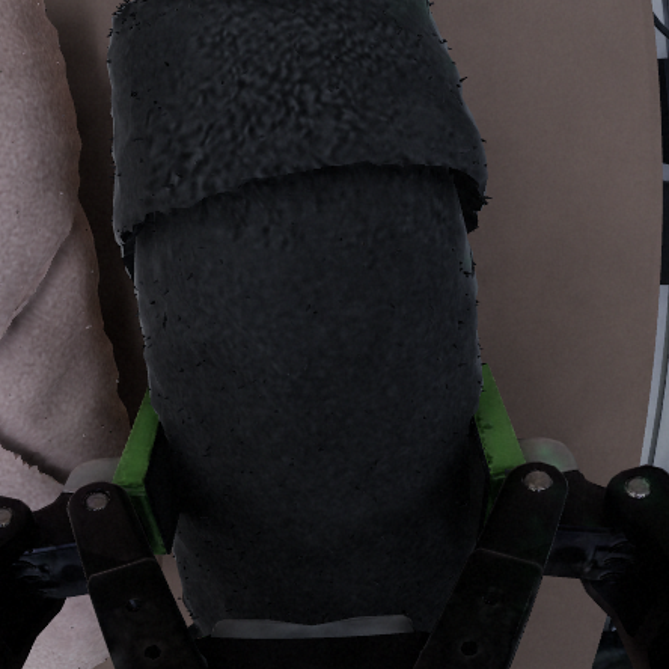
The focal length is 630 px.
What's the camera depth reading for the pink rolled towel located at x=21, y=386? It's 15.3 cm away.
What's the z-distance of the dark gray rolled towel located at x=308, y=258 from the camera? I'd say 9.9 cm.
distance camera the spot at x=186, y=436 Somewhere near 12.7 cm.
